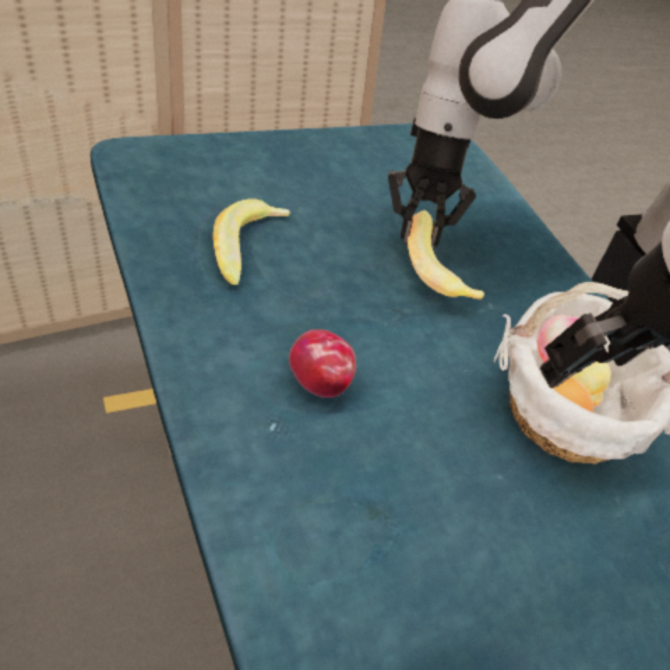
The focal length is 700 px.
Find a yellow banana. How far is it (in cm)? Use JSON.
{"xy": [427, 270], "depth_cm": 101.0}
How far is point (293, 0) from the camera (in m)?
1.405
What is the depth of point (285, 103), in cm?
156.5
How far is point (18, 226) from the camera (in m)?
1.478
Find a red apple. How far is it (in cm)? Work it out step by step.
Position in the image: (311, 358)
Endpoints: (293, 343), (351, 382)
Apparent size = √((351 - 293)² + (382 - 343)²) = 70 px
Actual size ≈ 8.5 cm
Distance = focal length × actual size / apparent size = 700 × 8.5 / 70 = 85.0 cm
